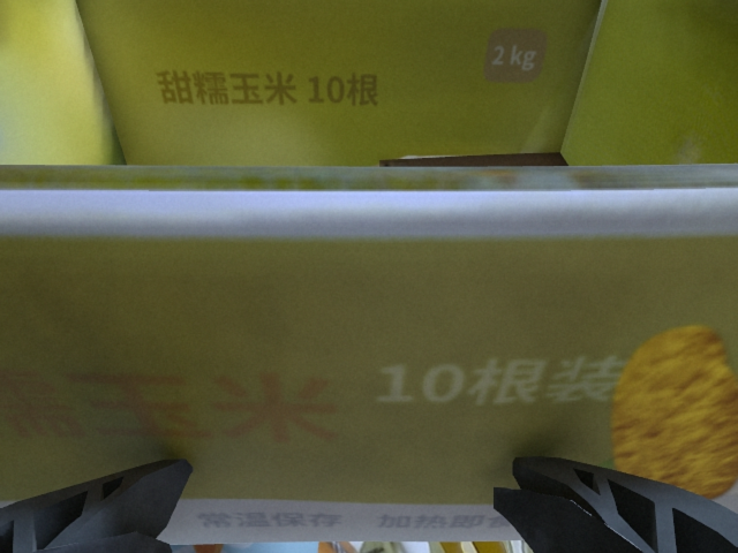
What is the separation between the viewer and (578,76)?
0.966 feet

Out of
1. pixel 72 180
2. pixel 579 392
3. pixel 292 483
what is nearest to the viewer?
pixel 72 180

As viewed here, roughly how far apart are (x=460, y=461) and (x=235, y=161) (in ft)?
0.870

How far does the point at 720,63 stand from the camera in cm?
18.5

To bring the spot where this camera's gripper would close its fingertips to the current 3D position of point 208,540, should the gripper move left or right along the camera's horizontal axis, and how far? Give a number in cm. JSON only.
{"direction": "left", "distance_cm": 4.4}

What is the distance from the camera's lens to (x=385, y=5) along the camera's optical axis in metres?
0.269

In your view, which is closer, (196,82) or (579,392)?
(579,392)

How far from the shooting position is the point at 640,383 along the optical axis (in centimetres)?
9.7

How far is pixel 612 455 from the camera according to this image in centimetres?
11.6

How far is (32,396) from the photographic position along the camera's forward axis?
0.097 m

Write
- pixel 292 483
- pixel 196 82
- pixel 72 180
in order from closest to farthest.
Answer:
pixel 72 180, pixel 292 483, pixel 196 82

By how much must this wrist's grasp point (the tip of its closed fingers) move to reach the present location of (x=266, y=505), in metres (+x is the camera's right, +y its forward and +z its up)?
(-0.023, 0.013, -0.011)

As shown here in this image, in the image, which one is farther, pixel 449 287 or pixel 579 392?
pixel 579 392

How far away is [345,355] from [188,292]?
1.16 inches

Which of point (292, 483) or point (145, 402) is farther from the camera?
point (292, 483)

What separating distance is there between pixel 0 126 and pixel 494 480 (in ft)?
0.778

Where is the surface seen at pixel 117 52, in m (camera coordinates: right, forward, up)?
(-0.146, 0.277, 0.130)

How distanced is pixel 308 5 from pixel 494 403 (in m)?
0.253

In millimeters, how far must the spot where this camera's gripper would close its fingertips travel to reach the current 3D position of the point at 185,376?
52

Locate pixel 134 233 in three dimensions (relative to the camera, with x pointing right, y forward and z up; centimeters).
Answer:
(-3.3, 6.8, 0.6)

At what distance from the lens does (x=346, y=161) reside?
1.064ft

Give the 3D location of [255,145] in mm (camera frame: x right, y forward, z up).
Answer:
(-75, 315, 86)

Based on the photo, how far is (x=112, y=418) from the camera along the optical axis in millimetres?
103

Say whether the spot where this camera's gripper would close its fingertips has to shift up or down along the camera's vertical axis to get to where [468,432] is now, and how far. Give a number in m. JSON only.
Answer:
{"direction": "up", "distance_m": 0.018}

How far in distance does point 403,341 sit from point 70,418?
0.246ft

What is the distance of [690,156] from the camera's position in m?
0.201

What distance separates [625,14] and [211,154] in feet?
0.834
